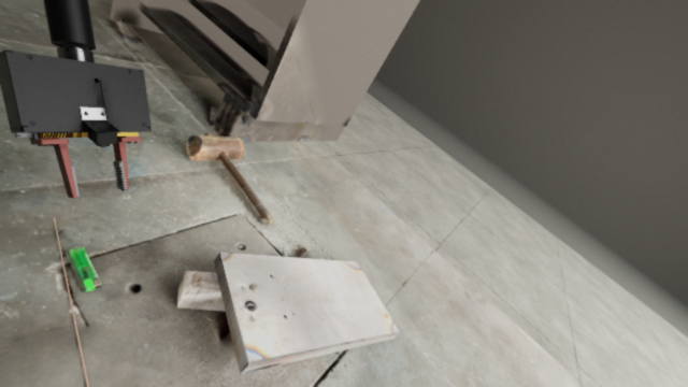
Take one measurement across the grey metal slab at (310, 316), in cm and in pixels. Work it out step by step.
Physical span ≈ 20.3 cm
Opposite edges: (297, 258), (320, 355)
Span in the image = sqrt((320 - 297)^2 + (355 - 258)^2) = 100 px
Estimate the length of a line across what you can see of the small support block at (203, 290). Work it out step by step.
Physical span ≈ 7.1 cm
Opposite edges: (178, 289), (220, 291)
Span in the image = sqrt((220 - 178)^2 + (291 - 289)^2) = 42 px
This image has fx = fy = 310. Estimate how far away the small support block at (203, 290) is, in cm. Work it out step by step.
Depth = focal length * physical span / span in the image = 310 * 7.1 / 42 = 52.4 cm
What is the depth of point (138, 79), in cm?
44.1
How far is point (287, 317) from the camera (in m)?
0.530
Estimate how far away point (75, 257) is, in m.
0.484
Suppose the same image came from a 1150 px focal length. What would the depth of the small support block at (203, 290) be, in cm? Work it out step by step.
Depth = focal length * physical span / span in the image = 1150 * 7.1 / 42 = 194.4 cm
